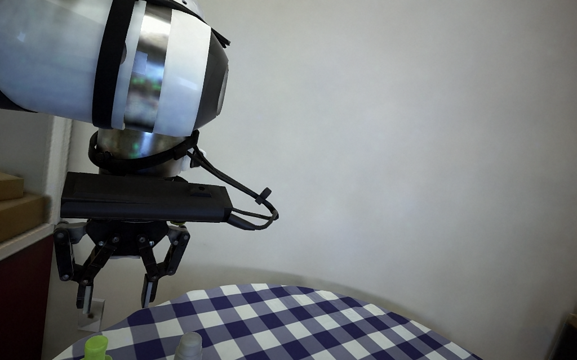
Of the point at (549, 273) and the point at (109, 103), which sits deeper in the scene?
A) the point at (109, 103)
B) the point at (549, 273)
B)
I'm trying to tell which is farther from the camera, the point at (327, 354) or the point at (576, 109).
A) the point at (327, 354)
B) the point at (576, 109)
B)
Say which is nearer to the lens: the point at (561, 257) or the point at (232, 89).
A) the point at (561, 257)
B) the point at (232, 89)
B)
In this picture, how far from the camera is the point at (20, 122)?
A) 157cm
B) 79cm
B)
